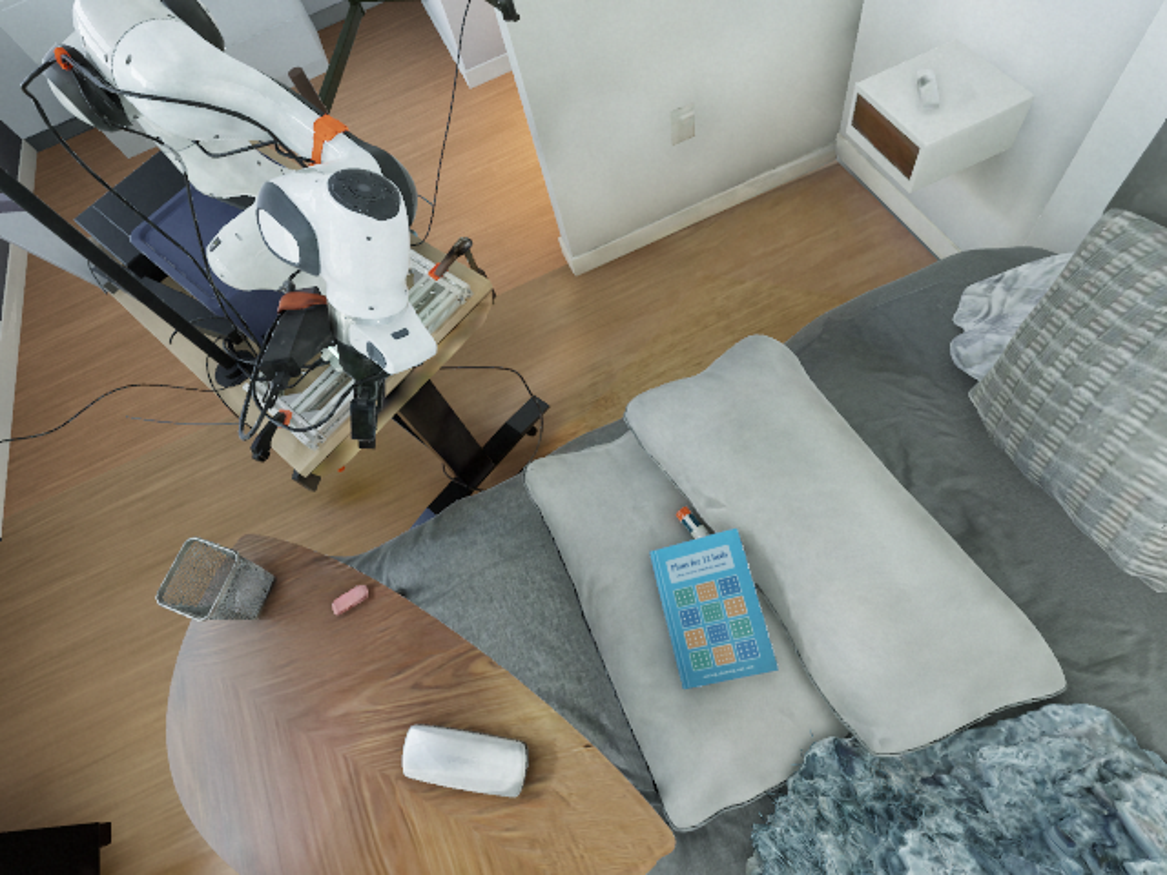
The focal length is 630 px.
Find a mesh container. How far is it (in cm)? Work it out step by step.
Position in the image: (258, 591)
Opposite edges: (171, 565), (262, 610)
Size in the image = sqrt((262 - 171)^2 + (610 - 565)^2) = 102 px
Physical size ≈ 13.8 cm
Depth = focal length * physical size / size in the image = 630 * 13.8 / 102 = 85.2 cm
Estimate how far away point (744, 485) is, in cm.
111.4
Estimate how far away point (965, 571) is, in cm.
106.1
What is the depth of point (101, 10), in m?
0.686
